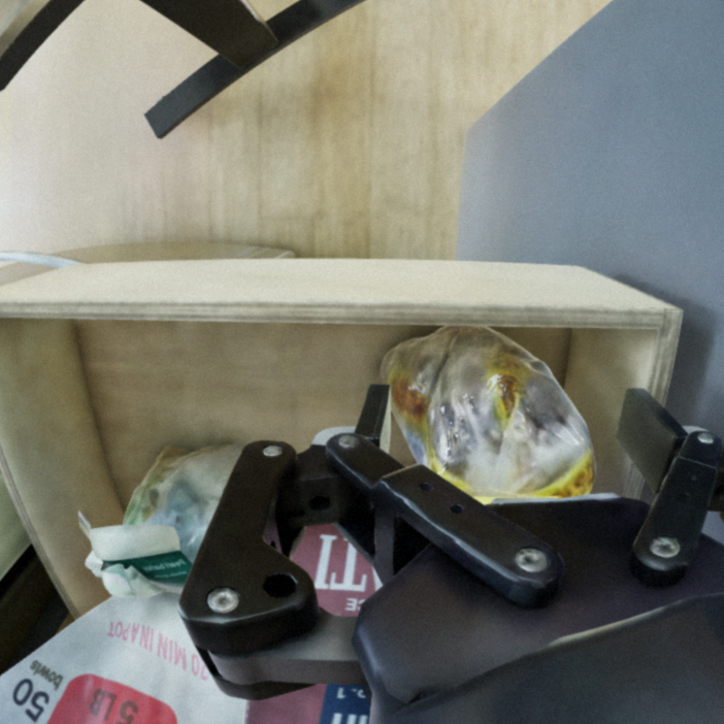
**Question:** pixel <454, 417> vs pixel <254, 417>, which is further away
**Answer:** Pixel <254, 417> is further away.

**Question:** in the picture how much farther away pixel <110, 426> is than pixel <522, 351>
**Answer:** About 10.3 cm further away.

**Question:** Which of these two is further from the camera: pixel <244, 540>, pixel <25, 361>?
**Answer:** Pixel <25, 361> is further away.

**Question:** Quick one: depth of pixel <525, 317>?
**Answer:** Maybe 14.4 cm.

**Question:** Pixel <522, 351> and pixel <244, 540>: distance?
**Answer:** Roughly 13.9 cm.

